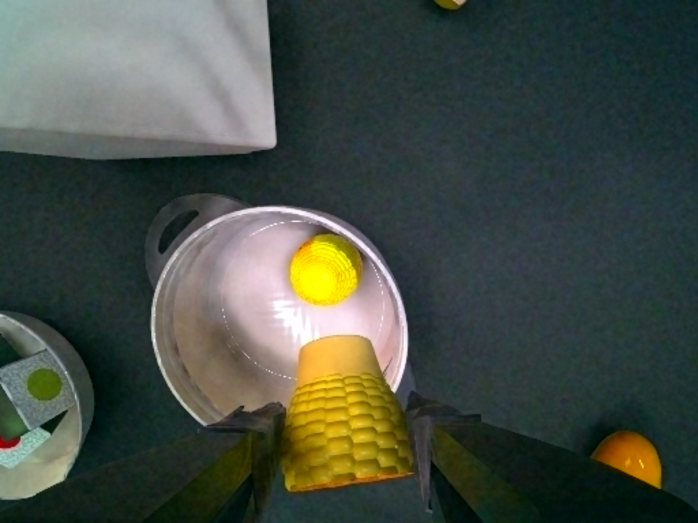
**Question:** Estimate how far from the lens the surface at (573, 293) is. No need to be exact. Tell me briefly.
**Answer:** 22 cm, roughly.

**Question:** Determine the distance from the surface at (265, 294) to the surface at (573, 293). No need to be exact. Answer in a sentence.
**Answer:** I get 17 cm.

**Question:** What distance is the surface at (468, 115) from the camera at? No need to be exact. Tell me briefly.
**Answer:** Around 21 cm.

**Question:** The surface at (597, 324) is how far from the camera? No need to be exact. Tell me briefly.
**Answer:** Roughly 22 cm.

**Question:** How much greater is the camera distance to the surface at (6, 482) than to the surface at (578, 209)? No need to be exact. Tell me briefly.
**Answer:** Looks like 4 cm.

